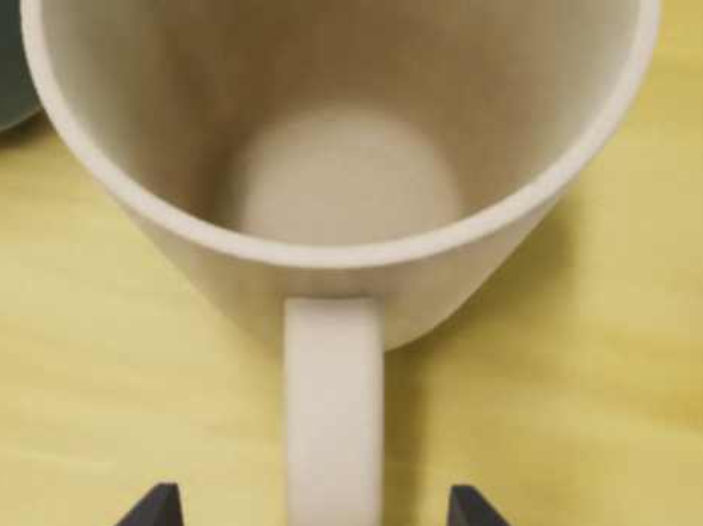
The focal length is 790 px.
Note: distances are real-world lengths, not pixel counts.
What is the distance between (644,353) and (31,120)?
6.84 inches

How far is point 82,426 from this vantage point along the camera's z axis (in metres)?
0.190

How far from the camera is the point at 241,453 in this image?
0.619ft

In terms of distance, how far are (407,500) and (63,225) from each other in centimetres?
11.5

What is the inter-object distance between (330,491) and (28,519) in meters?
0.108

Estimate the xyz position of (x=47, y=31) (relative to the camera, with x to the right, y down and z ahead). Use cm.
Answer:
(-4.3, -3.3, 11.0)

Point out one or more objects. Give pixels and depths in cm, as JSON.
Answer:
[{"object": "beige mug", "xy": [329, 215], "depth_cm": 20.5}]

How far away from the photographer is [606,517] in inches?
7.30

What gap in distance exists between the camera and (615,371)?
19.7 centimetres

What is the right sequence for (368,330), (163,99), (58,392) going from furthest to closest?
(58,392)
(163,99)
(368,330)

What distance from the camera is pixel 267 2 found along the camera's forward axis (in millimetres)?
173

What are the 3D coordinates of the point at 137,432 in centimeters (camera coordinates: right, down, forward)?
(-5.3, 4.2, 19.0)

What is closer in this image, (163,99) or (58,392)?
(163,99)

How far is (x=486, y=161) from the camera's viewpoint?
187 millimetres

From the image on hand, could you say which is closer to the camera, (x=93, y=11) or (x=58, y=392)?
(x=93, y=11)

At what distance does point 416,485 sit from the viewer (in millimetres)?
187

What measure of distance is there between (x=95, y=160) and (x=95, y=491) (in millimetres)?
112

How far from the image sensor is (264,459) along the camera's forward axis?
0.188 metres
